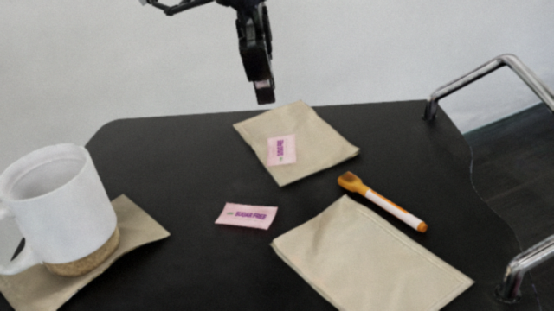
- Let me know the depth of the white mug located at (41,193). [metres]
- Around 0.560 metres
- Let me know the depth of the spot at pixel (464,168). [metres]
- Around 0.597 metres
- Let me know the depth of the pink sweetener sachet located at (284,145). [metres]
- Around 0.678 metres
- Let me know the depth of the pink packet located at (241,216). [metres]
- Around 0.584 metres
